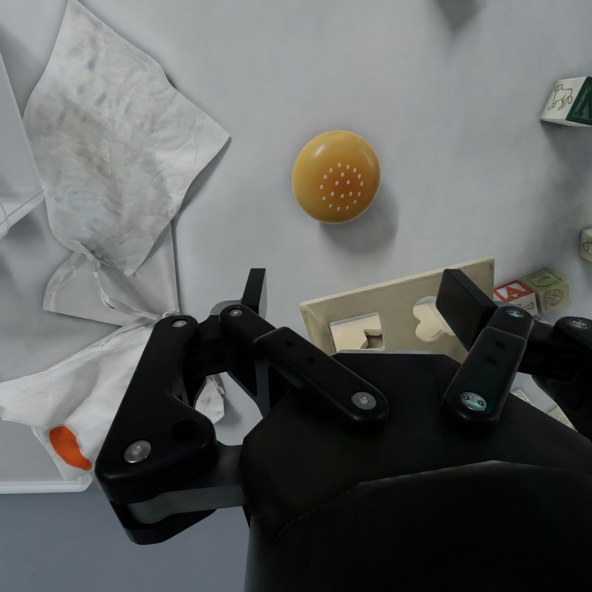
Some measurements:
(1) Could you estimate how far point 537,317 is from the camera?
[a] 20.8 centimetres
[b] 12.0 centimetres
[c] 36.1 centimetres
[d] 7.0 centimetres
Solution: [c]
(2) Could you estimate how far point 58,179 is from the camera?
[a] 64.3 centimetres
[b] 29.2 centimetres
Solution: [b]
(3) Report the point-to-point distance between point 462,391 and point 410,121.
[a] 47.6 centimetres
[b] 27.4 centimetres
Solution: [b]
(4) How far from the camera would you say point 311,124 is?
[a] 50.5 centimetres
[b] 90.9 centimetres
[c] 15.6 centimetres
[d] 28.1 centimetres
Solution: [d]
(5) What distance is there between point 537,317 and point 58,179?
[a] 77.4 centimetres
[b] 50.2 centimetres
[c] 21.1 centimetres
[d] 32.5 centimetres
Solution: [b]
